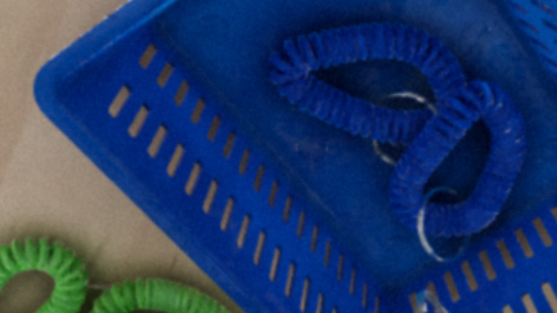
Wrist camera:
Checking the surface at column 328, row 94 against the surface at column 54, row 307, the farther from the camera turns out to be the surface at column 54, row 307.
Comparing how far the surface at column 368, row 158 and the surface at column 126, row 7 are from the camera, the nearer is the surface at column 126, row 7.
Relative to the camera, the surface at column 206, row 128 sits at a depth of 0.23 m.
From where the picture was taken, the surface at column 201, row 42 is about 0.24 m away.
